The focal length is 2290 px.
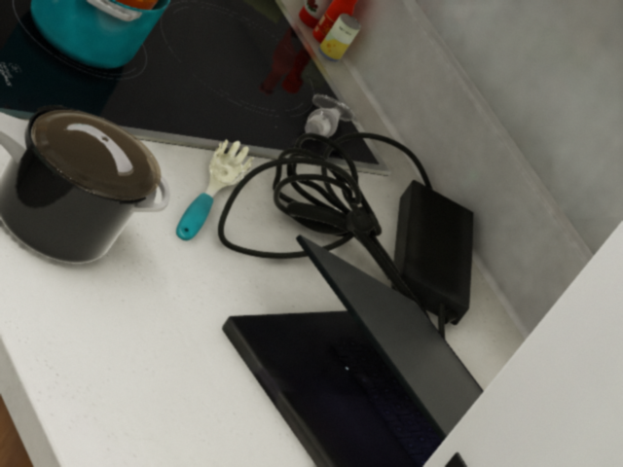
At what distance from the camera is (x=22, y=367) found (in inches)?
68.69

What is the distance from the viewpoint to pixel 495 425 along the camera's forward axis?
1140 mm

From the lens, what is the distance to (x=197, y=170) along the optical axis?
2096 mm

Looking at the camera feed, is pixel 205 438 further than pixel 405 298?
No

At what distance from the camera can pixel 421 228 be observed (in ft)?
7.144

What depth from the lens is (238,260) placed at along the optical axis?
2018mm

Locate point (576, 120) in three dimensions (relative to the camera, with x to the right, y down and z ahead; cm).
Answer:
(25.4, -10.9, 218.9)

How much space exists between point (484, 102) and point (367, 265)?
0.829 feet

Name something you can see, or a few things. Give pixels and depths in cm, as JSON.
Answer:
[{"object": "black power adapter", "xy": [431, 273], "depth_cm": 212.4}, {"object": "black pot", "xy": [25, 210], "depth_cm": 184.3}, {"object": "small yellow container", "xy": [328, 50], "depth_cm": 239.7}]

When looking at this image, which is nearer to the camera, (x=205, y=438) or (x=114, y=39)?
(x=205, y=438)

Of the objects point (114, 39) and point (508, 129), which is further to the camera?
point (508, 129)

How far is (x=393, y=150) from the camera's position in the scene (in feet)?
7.639

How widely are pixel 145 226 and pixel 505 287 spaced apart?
1.341 ft

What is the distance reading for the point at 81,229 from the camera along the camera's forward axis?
1844 millimetres

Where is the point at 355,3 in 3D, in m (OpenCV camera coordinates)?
(0.047, -0.242, 2.404)

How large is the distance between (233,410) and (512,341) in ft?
1.342

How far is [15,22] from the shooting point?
2.115 m

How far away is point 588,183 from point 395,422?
37.5 cm
